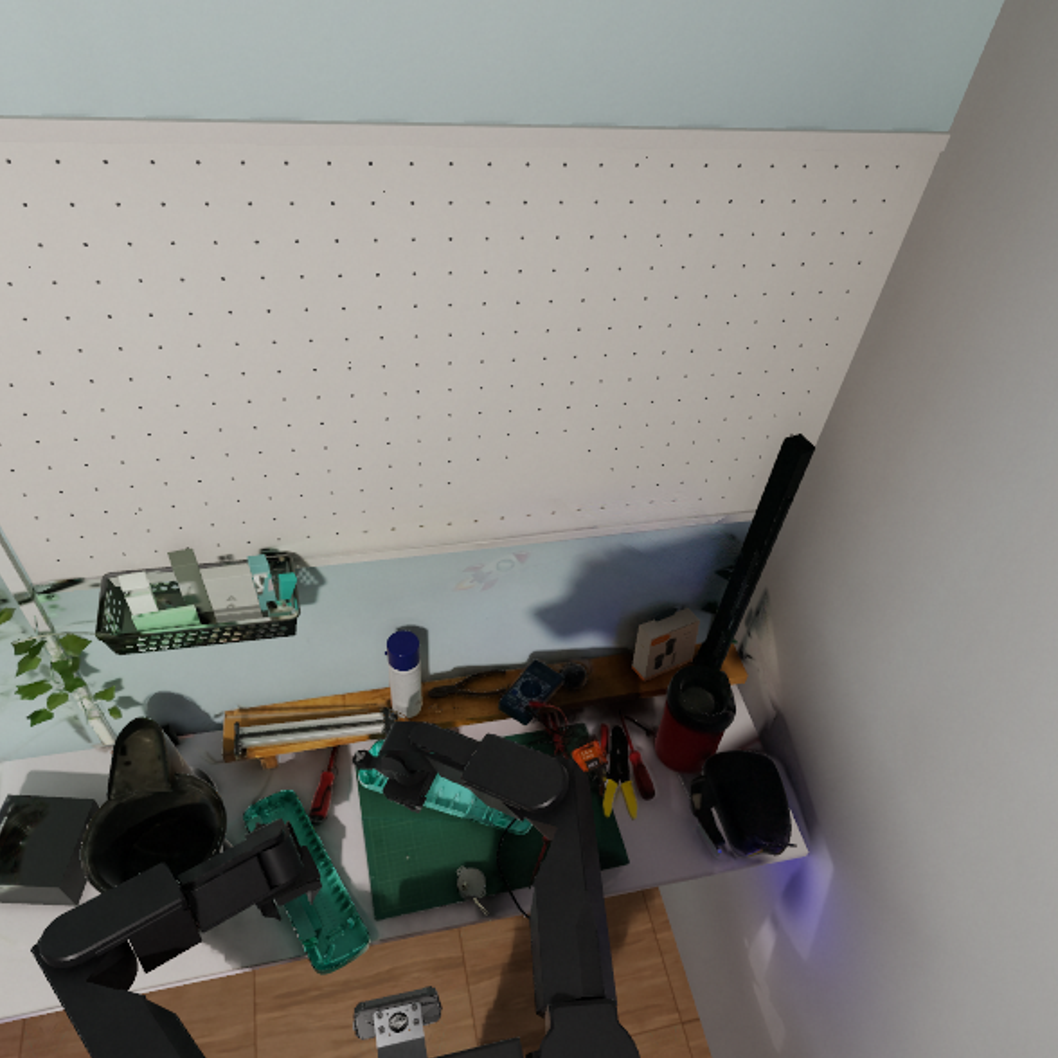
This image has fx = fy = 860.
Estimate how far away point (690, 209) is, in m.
1.04
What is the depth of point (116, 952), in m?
1.10
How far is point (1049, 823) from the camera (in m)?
1.02
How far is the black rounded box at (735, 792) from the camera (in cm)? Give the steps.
Real size ≈ 19.6 cm
Endpoints: (728, 750), (748, 856)
Size in the image = sqrt((748 - 728)^2 + (856 - 750)^2) = 108 px
Distance from the camera = focal length * real size / size in the image = 860 * 19.6 / 108 = 156.1 cm
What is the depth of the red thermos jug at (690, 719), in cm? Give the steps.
Real size ≈ 12.0 cm
Endpoints: (664, 713), (728, 728)
Size in the image = sqrt((728 - 664)^2 + (728 - 713)^2) = 66 px
Distance from the camera = focal length * real size / size in the image = 860 * 12.0 / 66 = 156.4 cm
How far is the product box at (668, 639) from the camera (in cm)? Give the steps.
Real size ≈ 13.9 cm
Endpoints: (633, 655), (697, 627)
Size in the image = sqrt((697 - 633)^2 + (655 - 627)^2) = 70 px
Distance from the camera = focal length * real size / size in the image = 860 * 13.9 / 70 = 170.8 cm
